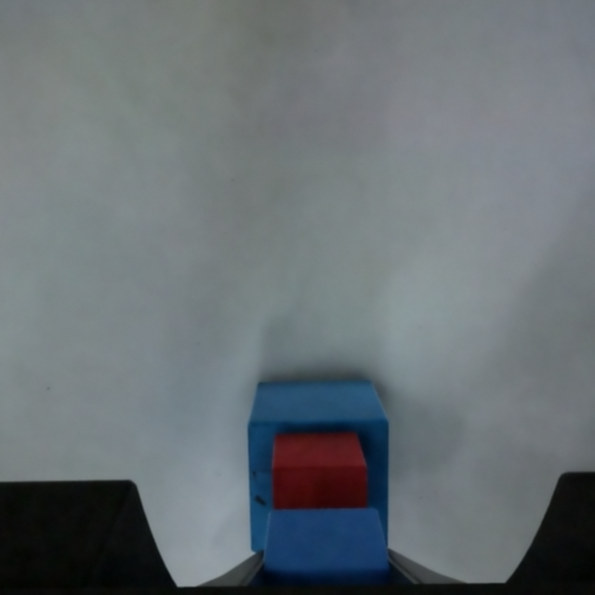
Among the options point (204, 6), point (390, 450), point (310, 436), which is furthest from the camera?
point (390, 450)

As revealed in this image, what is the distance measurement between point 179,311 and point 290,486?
0.100 metres

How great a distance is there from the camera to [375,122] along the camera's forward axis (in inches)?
9.26

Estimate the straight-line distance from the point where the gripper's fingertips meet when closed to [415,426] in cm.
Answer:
11.2

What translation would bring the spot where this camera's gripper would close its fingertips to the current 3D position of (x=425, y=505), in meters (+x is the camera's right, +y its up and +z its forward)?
(0.051, -0.023, 0.107)

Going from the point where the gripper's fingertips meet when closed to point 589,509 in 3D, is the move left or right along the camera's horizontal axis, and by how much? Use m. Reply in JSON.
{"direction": "right", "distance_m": 0.017}

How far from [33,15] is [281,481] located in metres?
0.202

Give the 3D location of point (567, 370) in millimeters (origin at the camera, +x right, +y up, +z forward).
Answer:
(117, -32, 250)

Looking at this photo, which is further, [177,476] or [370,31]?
[177,476]

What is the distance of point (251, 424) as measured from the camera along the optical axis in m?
0.202

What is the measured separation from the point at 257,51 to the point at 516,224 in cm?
12.8

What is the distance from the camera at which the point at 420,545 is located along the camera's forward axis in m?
0.261

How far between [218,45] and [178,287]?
100 millimetres

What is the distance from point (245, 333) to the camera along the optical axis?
0.812ft

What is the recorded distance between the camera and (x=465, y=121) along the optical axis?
23.5 cm

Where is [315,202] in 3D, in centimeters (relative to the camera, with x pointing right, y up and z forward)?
(0.8, 4.0, 24.0)

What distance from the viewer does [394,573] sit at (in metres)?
0.124

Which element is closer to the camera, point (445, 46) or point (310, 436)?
point (310, 436)

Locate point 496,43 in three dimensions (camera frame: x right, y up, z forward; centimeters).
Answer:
(8.0, 10.2, 23.1)

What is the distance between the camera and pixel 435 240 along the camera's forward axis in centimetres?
24.2

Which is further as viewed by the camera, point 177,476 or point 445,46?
point 177,476

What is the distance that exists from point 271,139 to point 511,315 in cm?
12.5

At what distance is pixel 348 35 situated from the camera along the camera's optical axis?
23.0 cm

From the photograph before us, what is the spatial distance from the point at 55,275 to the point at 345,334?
12.5 centimetres

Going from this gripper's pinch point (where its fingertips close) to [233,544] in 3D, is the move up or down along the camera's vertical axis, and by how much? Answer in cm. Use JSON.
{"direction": "down", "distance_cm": 4.2}

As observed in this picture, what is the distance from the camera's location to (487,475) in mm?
257

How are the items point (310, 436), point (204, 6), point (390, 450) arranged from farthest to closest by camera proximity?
point (390, 450)
point (204, 6)
point (310, 436)
